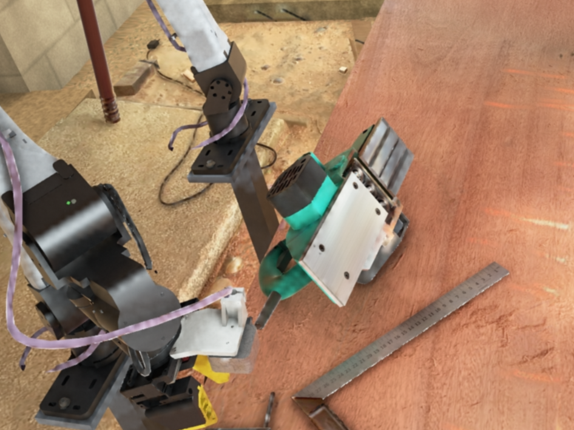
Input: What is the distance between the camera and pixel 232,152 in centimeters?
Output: 128.1 cm from the camera.
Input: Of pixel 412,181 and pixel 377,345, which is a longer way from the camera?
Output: Pixel 412,181, by depth.
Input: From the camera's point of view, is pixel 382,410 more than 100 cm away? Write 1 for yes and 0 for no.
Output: 0
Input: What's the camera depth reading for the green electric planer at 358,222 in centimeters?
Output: That's 96.7 cm.
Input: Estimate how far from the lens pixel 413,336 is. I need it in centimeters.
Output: Its depth is about 91.5 cm.
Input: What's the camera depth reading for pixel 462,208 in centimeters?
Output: I'd say 107.0 cm.
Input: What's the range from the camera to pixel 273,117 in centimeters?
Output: That's 263.7 cm.
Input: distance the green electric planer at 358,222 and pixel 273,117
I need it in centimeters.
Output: My estimate is 170.7 cm.
